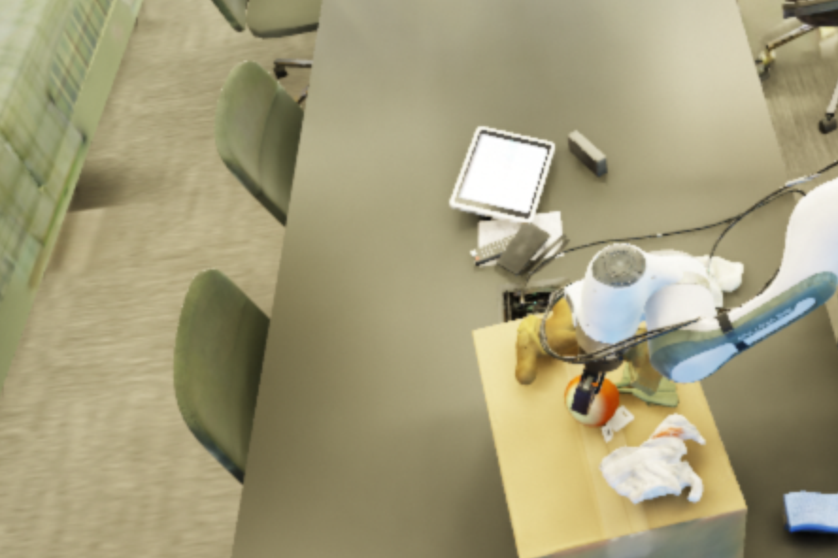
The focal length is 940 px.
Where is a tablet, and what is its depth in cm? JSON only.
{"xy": [495, 166], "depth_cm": 225.4}
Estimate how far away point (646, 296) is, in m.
1.26
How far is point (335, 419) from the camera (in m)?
1.94
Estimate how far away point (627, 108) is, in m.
2.41
